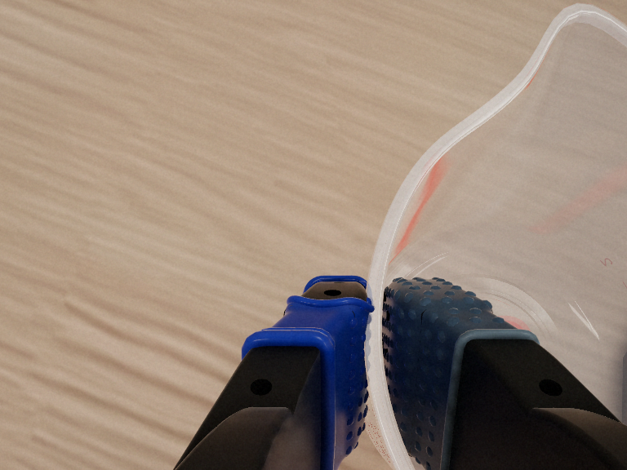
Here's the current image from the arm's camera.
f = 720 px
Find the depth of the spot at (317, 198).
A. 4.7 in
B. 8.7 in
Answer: B
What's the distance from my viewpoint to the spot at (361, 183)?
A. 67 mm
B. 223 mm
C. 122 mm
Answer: B
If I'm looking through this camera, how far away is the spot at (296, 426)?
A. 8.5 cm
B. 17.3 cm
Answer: A
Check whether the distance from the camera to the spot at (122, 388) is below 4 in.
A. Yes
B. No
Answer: B
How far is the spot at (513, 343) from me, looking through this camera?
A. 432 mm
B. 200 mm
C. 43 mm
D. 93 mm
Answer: D
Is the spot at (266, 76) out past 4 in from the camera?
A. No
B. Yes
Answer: B
